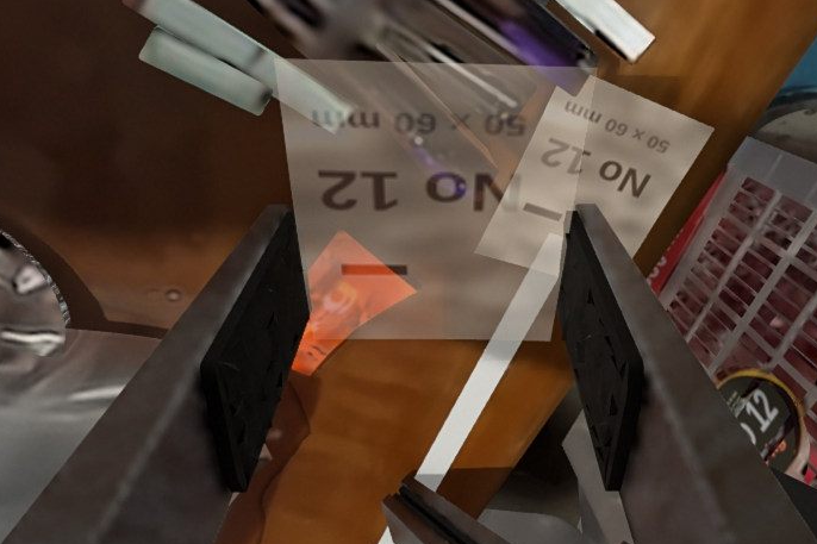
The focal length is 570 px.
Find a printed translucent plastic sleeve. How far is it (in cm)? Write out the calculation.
Position in the image: (430, 225)
Opposite edges: (292, 198), (572, 206)
Apparent size = √((572 − 292)² + (206 − 198)²) = 280 px
True size ≈ 5.0 cm
Depth = focal length × true size / apparent size = 570 × 5.0 / 280 = 10.2 cm
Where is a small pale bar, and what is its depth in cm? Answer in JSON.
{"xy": [168, 16], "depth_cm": 12.8}
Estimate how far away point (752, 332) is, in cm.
48.3
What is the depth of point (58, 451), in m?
0.149
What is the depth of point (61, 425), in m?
0.152
